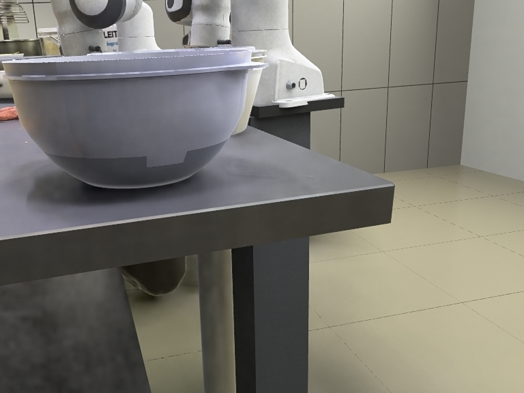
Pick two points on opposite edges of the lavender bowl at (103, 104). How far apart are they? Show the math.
Actual size ≈ 21.0 cm
Edge pixels: (22, 125), (241, 115)
Size in pixels = √((241 - 22)² + (125 - 115)²) = 219 px
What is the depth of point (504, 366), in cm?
161.7
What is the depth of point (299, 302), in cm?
117.5
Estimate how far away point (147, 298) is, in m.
2.148
